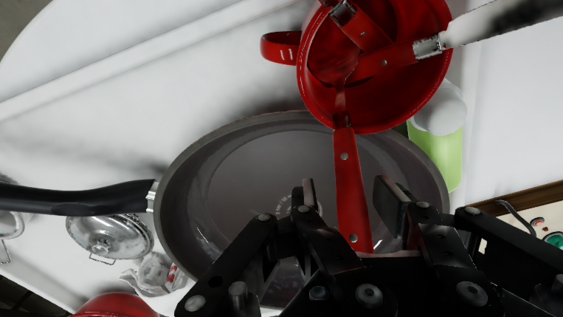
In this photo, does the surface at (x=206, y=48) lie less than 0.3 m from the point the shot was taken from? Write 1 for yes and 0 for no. 1
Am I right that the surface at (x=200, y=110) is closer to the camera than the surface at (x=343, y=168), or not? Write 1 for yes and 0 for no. 0
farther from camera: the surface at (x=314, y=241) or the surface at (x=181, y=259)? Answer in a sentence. Between the surface at (x=314, y=241) and the surface at (x=181, y=259), the greater distance from the camera belongs to the surface at (x=181, y=259).
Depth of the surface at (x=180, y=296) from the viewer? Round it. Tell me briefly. The surface at (x=180, y=296) is at a depth of 0.35 m.
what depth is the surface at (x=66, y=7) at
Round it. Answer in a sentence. The distance between the lens and the surface at (x=66, y=7) is 0.22 m.
